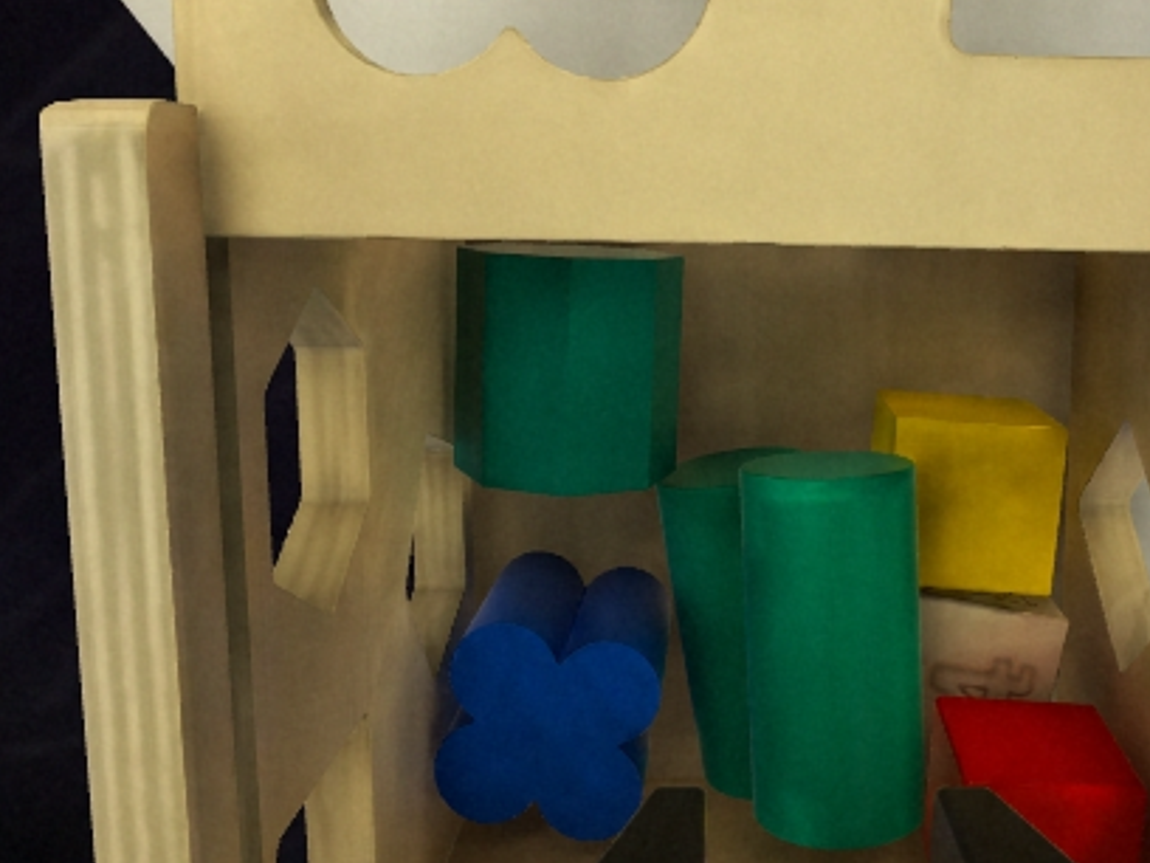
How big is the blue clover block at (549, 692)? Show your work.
True span ~ 3.5 cm
Endpoints: (451, 676), (656, 711)
Span in pixels = sqrt((656 - 451)**2 + (711 - 676)**2) = 208 px
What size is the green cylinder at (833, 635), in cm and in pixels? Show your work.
True span ~ 6.3 cm
Endpoints: (826, 451), (842, 848)
Span in pixels = sqrt((842 - 826)**2 + (848 - 451)**2) = 397 px
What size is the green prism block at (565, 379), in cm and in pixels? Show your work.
True span ~ 4.4 cm
Endpoints: (561, 496), (571, 245)
Span in pixels = sqrt((571 - 561)**2 + (496 - 245)**2) = 251 px
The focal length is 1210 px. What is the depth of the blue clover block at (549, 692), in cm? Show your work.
Distance from the camera = focal length * true span / span in pixels = 1210 * 3.5 / 208 = 20.4 cm
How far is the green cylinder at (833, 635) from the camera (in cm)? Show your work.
Distance from the camera = focal length * true span / span in pixels = 1210 * 6.3 / 397 = 19.2 cm
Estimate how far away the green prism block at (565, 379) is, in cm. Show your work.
Distance from the camera = focal length * true span / span in pixels = 1210 * 4.4 / 251 = 21.2 cm
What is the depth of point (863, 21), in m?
0.116
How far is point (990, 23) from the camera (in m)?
0.243
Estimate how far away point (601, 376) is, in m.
0.202
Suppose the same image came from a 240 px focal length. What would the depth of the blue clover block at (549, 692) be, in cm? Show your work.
Distance from the camera = focal length * true span / span in pixels = 240 * 3.5 / 208 = 4.0 cm
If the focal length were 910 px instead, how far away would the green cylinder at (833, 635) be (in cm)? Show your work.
Distance from the camera = focal length * true span / span in pixels = 910 * 6.3 / 397 = 14.4 cm
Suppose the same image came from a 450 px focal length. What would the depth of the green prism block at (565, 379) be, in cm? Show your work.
Distance from the camera = focal length * true span / span in pixels = 450 * 4.4 / 251 = 7.9 cm
